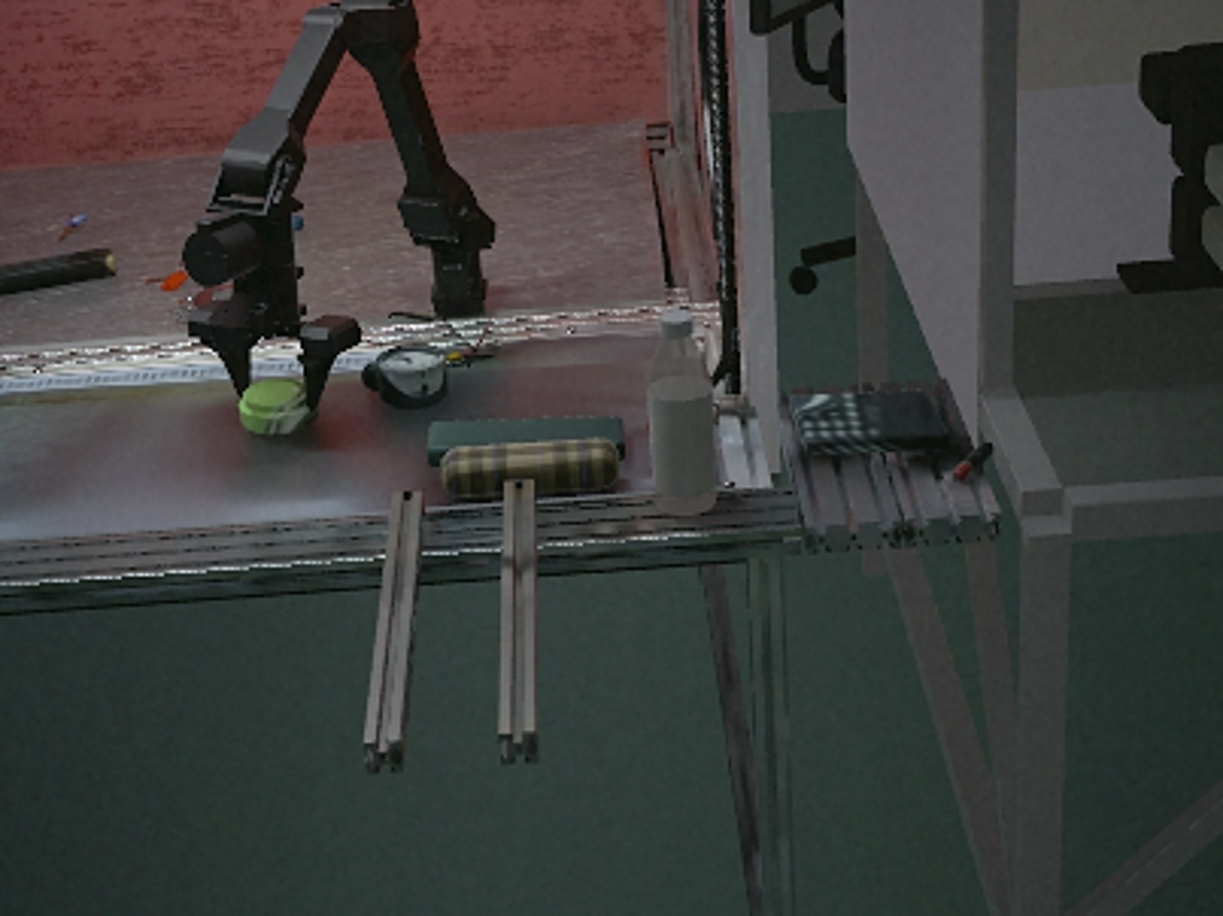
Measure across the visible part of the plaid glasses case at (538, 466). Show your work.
Real span ~ 17.4 cm
Opposite edges: (440, 473), (619, 462)
Span in the image = sqrt((619 - 440)**2 + (473 - 462)**2) = 179 px
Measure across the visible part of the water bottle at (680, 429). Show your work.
Real span ~ 19.8 cm
Opposite edges: (674, 309), (685, 515)
Span in the image = sqrt((685 - 674)**2 + (515 - 309)**2) = 206 px
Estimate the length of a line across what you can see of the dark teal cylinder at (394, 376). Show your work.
Real span ~ 9.8 cm
Opposite edges: (361, 376), (449, 376)
Span in the image = 449 - 361 = 88 px
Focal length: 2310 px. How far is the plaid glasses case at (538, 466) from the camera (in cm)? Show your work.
Depth = focal length * real span / span in the image = 2310 * 17.4 / 179 = 224.5 cm
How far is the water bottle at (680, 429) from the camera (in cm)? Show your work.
Depth = focal length * real span / span in the image = 2310 * 19.8 / 206 = 222.0 cm
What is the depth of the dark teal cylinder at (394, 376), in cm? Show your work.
Depth = focal length * real span / span in the image = 2310 * 9.8 / 88 = 257.2 cm
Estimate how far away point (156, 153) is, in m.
3.371
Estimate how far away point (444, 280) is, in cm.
267.7
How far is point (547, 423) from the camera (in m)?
2.349
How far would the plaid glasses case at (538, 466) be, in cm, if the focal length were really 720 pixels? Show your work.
Depth = focal length * real span / span in the image = 720 * 17.4 / 179 = 70.0 cm
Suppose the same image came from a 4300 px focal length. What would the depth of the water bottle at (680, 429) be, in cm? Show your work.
Depth = focal length * real span / span in the image = 4300 * 19.8 / 206 = 413.3 cm
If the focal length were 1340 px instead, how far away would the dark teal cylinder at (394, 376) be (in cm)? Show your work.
Depth = focal length * real span / span in the image = 1340 * 9.8 / 88 = 149.2 cm
